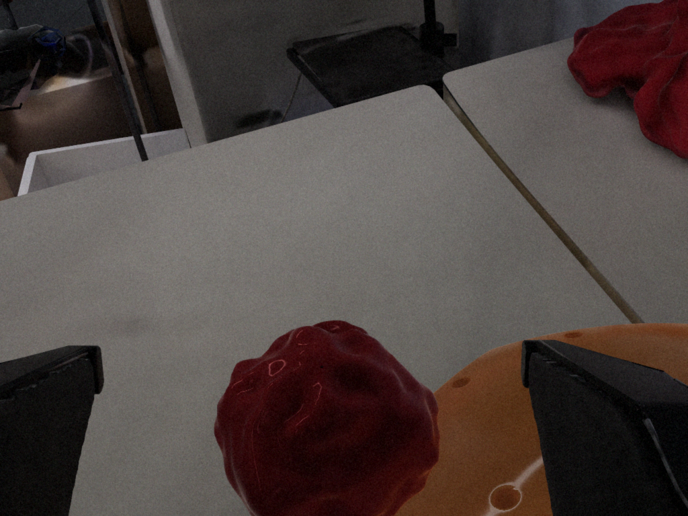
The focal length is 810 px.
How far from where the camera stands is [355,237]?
0.536 meters

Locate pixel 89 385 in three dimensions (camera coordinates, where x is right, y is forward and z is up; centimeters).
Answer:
(-2.8, 8.9, -1.4)

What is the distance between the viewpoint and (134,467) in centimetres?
41.8

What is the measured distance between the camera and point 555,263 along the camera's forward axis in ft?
1.638

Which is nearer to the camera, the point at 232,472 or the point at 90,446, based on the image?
the point at 232,472

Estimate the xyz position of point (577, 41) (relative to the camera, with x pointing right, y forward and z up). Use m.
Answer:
(0.188, 0.651, 0.175)

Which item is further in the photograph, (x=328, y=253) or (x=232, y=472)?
(x=328, y=253)

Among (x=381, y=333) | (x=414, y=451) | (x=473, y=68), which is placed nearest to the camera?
(x=414, y=451)

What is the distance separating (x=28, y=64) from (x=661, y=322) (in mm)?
1650

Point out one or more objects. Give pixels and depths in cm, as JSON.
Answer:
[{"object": "red lollipop", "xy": [333, 423], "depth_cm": 9.2}]

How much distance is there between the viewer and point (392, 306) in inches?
19.11

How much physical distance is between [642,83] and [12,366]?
1.906ft

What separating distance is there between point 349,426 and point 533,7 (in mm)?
1304

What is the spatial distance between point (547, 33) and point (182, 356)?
0.991m

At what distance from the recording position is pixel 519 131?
60.6cm

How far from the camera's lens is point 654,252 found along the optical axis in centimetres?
49.7

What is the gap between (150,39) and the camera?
1.647 metres

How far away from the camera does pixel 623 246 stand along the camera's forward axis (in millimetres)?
503
